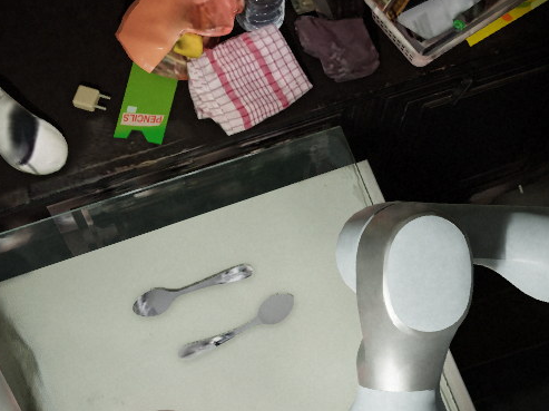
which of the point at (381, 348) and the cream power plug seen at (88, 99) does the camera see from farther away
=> the cream power plug seen at (88, 99)
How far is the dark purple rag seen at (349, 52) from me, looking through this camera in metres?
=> approx. 1.50 metres
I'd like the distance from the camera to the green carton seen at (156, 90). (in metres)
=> approx. 1.50 metres
